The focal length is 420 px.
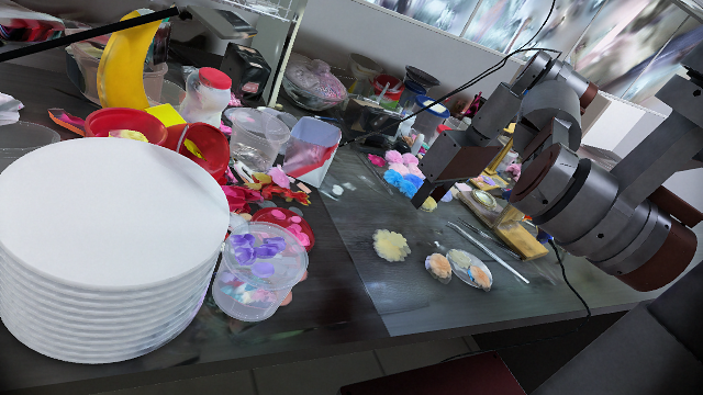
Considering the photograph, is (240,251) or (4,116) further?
(4,116)

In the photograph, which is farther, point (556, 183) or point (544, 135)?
point (544, 135)

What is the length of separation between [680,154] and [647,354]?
47.3 centimetres

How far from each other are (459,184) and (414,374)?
0.514m

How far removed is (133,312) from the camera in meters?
0.365

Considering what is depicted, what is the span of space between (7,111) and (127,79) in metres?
0.167

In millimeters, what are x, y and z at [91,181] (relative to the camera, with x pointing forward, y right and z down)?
(405, -251, -15)

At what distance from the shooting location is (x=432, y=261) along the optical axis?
72.9cm

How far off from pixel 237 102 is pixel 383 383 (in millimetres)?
760

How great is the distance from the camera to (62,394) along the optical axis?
1.271ft

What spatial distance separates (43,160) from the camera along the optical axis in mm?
400

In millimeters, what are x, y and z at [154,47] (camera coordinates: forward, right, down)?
(727, -341, -260)

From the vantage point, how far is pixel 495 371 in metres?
1.239

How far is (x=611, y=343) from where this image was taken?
0.702 m

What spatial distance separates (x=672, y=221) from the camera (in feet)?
1.224

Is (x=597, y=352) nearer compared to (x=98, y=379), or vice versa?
(x=98, y=379)

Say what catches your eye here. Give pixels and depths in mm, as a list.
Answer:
- black box (236,64): 903 mm
- long black bar (75,37): 523 mm

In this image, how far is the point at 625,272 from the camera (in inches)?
14.88
